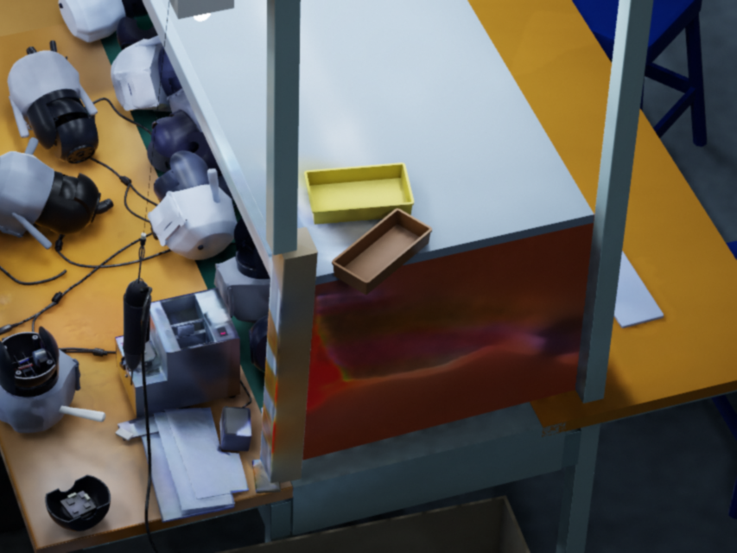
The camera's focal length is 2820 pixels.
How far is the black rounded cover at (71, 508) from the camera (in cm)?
458.2
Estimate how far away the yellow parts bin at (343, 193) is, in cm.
440.8
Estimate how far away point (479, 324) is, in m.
4.535
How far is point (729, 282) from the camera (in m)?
4.920
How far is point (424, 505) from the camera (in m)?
5.538
